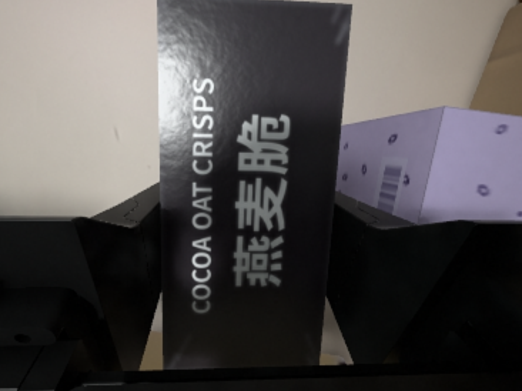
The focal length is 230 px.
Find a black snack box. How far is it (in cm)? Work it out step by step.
Position in the image: (221, 221)
Opposite edges: (159, 181), (336, 181)
Size in pixels = 336 - 159 = 177 px
Physical size ≈ 5.6 cm
Distance from the camera = focal length · physical size / size in pixels = 230 · 5.6 / 177 = 7.3 cm
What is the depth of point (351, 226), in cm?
6.9
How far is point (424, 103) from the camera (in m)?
0.231
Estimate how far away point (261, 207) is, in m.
0.075
